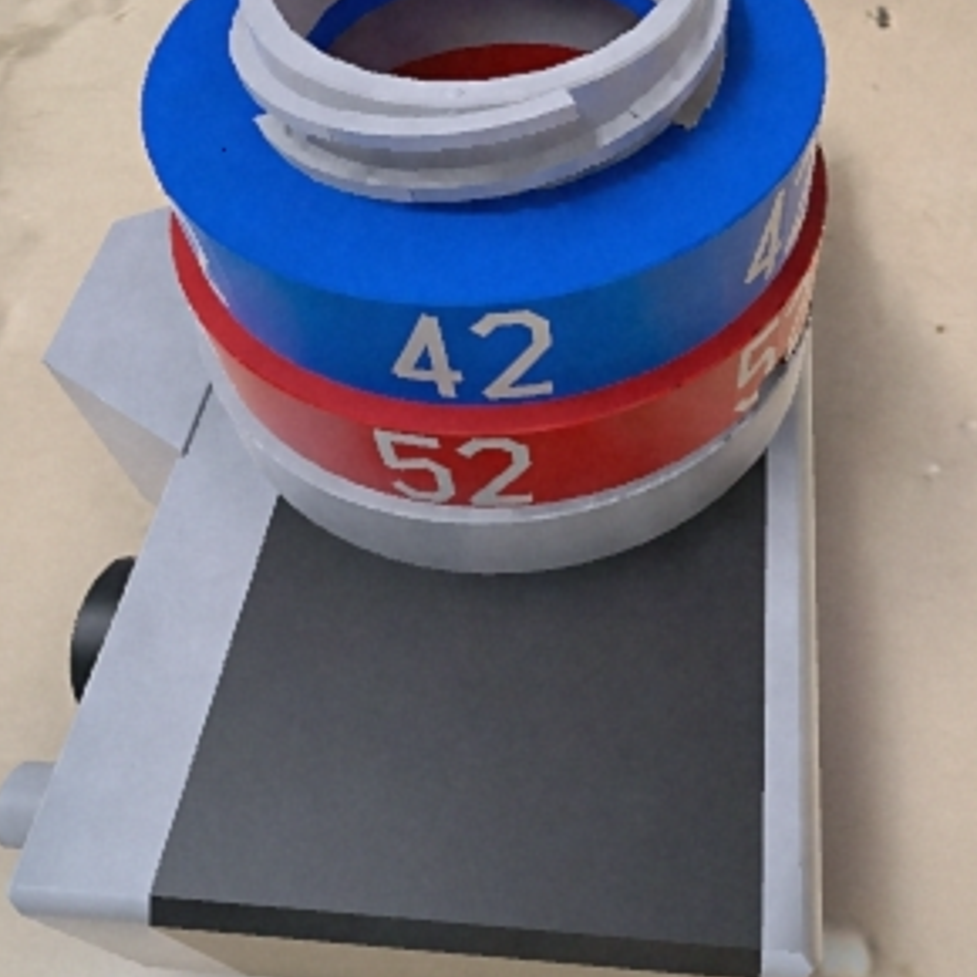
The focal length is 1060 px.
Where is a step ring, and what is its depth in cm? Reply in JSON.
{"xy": [581, 284], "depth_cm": 7.8}
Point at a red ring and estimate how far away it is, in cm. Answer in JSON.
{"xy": [456, 473], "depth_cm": 9.1}
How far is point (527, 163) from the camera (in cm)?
8.0
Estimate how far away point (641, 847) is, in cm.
8.8
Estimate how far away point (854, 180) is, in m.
0.182
